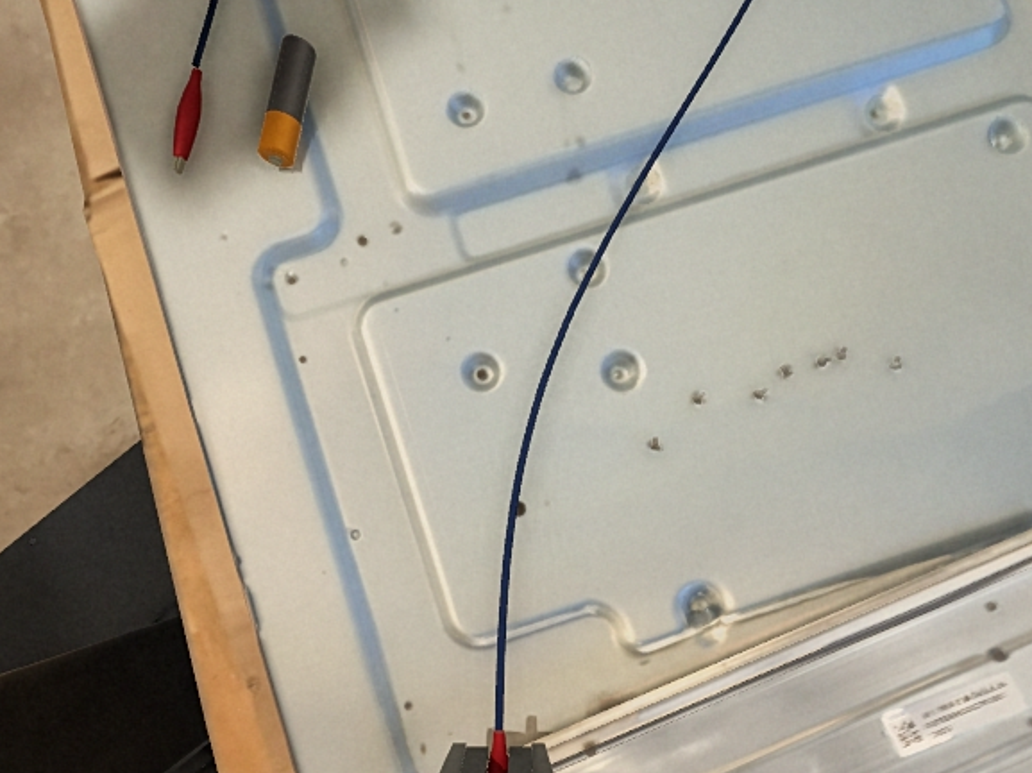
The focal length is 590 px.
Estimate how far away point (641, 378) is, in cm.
23.9
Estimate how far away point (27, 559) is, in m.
0.744
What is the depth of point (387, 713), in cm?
22.8
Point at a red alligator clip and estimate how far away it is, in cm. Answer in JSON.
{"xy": [183, 136], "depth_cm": 24.0}
